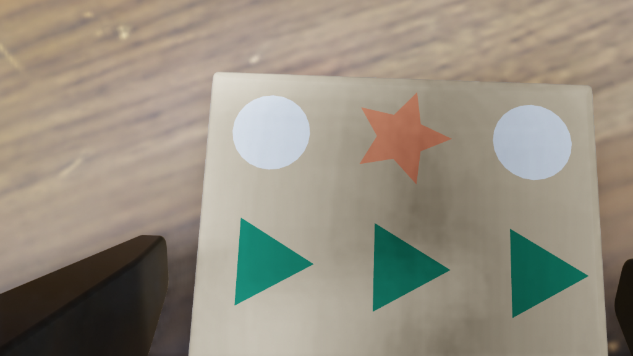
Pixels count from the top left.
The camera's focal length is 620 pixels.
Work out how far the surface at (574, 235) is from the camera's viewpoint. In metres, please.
0.087 metres
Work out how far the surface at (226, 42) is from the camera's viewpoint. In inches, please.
6.1 inches
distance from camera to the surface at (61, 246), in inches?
5.7 inches
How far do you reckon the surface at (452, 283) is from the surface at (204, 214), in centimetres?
3.6 centimetres
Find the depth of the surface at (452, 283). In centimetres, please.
8.5 centimetres
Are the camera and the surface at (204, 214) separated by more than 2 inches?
yes
